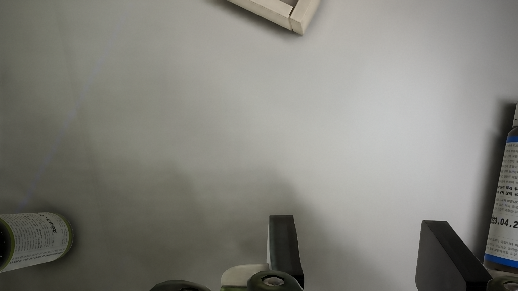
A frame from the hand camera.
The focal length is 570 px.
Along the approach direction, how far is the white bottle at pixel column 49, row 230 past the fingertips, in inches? 3.3 in
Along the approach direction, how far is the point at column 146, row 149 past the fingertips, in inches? 4.6 in
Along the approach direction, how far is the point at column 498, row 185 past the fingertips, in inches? 3.7 in
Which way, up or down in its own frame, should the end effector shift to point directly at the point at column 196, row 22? Up
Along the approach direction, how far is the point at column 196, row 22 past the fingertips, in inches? 5.5 in
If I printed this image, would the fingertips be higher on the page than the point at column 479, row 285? Yes
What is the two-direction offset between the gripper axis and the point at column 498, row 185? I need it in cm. Right: 8.3 cm, down: 1.5 cm
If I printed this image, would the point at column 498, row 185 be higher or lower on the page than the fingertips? Higher
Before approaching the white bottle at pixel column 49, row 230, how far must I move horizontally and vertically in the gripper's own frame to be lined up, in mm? Left: 122 mm, down: 32 mm
